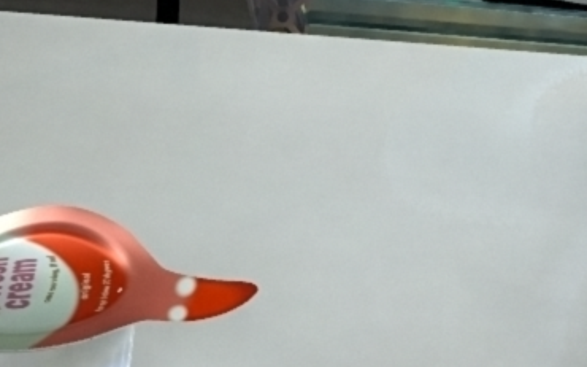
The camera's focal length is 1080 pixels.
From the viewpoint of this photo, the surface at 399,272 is 23 cm away.
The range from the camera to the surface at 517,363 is 20 cm.
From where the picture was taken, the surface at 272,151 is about 28 cm away.
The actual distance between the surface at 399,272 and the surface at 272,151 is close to 7 cm.
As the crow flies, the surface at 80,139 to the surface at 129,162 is 2 cm.
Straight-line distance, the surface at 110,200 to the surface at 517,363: 10 cm.
